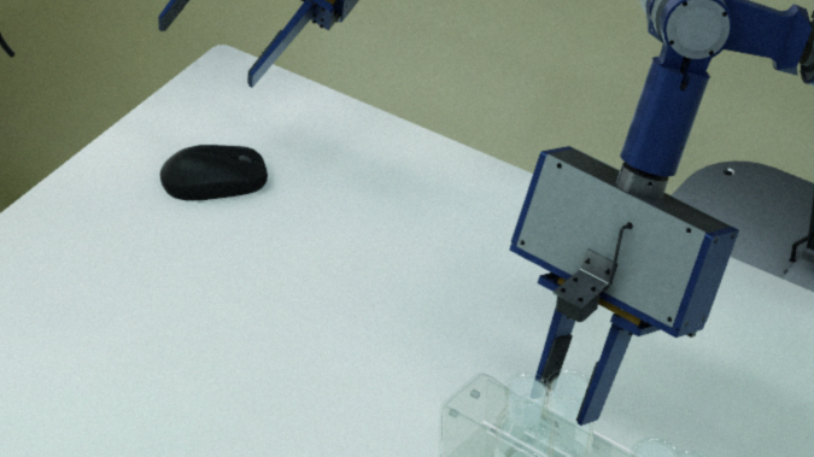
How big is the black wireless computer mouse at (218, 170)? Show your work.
Actual size ≈ 9.6 cm
Endpoints: (160, 176), (266, 166)
Apparent size = √((266 - 160)² + (176 - 166)²) = 106 px
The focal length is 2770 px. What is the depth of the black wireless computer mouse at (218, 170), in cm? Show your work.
Depth = focal length × actual size / apparent size = 2770 × 9.6 / 106 = 250.9 cm
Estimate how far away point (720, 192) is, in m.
3.067
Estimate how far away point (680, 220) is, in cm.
202.0
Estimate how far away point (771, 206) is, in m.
3.046
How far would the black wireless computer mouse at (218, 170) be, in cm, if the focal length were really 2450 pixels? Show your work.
Depth = focal length × actual size / apparent size = 2450 × 9.6 / 106 = 221.9 cm
